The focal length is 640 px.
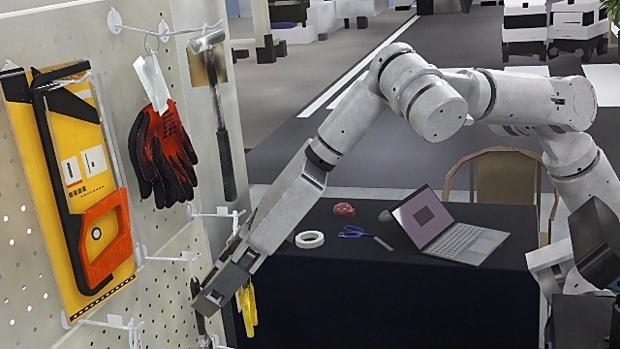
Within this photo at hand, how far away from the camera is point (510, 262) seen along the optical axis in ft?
7.308

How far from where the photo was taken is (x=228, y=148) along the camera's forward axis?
107.0 centimetres

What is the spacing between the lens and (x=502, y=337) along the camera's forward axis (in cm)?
227.1

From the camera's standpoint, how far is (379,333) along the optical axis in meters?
2.417

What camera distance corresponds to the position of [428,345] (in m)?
2.372

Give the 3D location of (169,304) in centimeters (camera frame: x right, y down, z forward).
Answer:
(-23.5, 21.8, 106.5)

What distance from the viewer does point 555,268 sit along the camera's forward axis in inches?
45.96

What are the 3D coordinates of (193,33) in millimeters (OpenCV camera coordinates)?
(-494, -597, 2700)

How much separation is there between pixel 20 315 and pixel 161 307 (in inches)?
12.59

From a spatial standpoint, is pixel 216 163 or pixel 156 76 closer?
pixel 156 76

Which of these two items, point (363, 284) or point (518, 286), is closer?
point (518, 286)

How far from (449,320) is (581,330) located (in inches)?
59.43

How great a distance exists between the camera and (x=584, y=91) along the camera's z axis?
0.957 m

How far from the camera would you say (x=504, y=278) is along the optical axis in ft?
7.195

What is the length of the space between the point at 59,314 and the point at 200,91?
2.044 meters

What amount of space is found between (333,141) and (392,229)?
1.772 m

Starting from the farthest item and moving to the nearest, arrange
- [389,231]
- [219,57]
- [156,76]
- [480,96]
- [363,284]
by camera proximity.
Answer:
[389,231] → [363,284] → [219,57] → [156,76] → [480,96]
